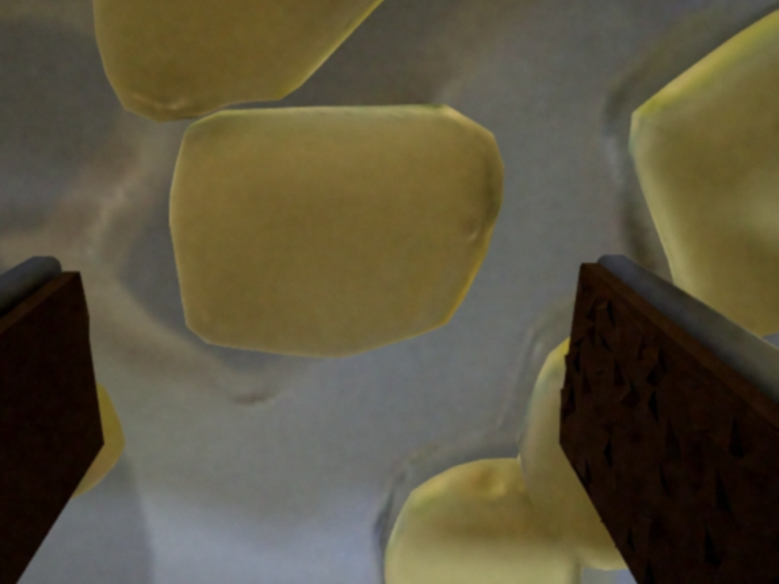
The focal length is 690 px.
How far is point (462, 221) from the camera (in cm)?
9.1
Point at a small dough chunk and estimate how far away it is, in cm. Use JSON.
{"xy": [392, 244], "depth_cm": 9.1}
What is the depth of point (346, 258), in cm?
9.2
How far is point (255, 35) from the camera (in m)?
0.080
